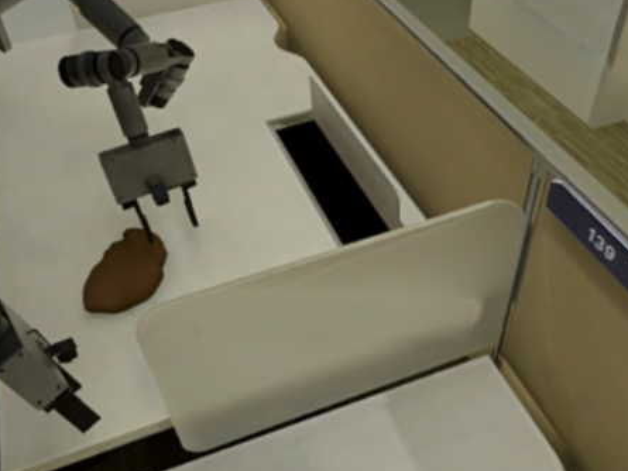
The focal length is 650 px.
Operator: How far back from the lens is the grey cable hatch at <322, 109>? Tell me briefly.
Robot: The depth is 146.5 centimetres.
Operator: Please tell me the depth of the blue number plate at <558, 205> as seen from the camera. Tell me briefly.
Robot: 86.3 centimetres from the camera.
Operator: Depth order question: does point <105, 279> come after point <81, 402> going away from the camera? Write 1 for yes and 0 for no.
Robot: 1
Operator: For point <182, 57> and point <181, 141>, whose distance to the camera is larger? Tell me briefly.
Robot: point <182, 57>
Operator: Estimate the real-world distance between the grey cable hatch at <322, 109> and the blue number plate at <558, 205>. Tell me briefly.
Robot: They're about 71.8 centimetres apart.
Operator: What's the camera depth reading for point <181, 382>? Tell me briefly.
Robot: The depth is 91.8 centimetres.
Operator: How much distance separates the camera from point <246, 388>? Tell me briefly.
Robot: Maybe 98.1 centimetres.
